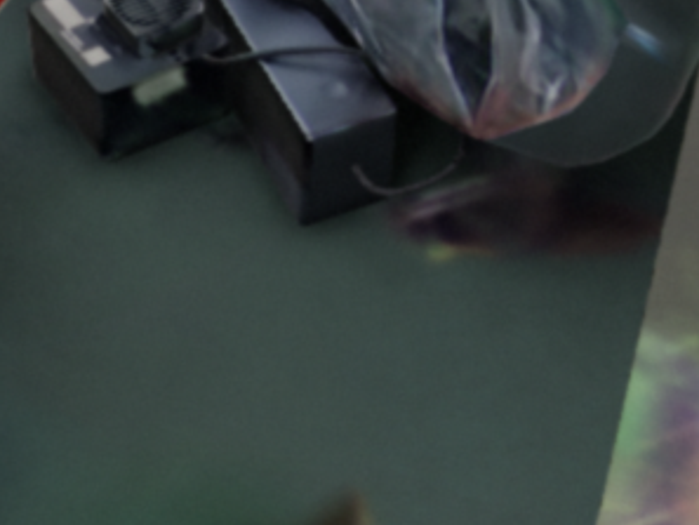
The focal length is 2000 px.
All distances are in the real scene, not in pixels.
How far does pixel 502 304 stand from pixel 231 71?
17.9 cm

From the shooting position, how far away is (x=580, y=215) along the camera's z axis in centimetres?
94.6

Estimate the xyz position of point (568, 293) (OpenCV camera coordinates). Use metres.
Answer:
(0.099, 0.014, 0.912)

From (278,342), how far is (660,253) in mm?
349

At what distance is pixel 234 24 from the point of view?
94.5 centimetres

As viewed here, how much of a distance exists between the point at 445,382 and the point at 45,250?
0.642ft

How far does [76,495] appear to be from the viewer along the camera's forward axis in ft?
2.703

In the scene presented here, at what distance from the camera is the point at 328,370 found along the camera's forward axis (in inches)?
34.45

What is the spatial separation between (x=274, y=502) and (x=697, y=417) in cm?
26.9

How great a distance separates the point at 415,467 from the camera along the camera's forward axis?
0.841 m

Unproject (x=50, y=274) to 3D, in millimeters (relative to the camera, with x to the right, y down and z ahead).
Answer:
(-136, 5, 908)

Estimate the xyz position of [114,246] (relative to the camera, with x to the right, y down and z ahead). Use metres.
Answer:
(-0.109, -0.008, 0.921)

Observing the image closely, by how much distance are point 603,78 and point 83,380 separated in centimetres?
25.7

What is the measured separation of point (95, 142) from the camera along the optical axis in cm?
95.5

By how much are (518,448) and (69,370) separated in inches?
7.75

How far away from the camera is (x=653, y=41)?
82.4cm

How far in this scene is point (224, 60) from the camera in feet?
3.061

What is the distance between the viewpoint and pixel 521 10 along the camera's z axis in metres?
0.847
